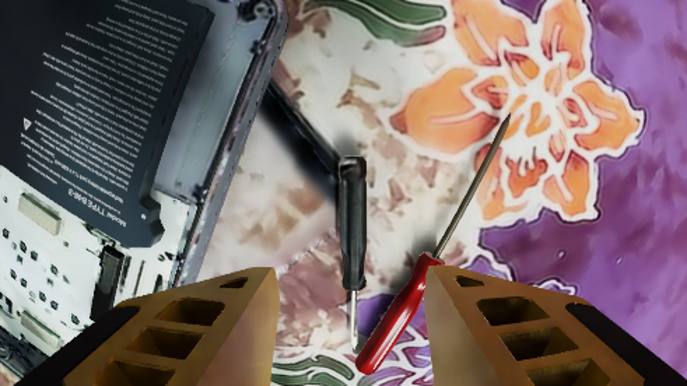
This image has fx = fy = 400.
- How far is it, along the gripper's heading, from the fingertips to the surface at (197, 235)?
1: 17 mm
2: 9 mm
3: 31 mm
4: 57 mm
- 3
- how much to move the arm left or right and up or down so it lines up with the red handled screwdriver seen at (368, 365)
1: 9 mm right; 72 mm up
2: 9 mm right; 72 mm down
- 2
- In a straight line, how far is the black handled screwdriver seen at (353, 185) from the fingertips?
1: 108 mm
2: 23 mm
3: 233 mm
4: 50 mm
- 4
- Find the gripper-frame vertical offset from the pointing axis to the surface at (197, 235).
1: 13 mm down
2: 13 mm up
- 1
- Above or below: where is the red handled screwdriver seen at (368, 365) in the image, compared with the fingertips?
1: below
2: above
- 1
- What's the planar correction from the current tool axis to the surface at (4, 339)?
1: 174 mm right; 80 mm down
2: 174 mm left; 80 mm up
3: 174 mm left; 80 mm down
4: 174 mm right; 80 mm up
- 3
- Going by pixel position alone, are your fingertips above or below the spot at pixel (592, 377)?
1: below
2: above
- 2
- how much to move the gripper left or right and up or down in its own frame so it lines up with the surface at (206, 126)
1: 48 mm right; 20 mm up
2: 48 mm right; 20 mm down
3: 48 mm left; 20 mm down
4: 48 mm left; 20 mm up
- 4
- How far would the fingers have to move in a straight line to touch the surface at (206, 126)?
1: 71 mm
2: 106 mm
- 1
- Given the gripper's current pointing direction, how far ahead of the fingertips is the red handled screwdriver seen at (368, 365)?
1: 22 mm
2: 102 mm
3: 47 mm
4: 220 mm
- 1
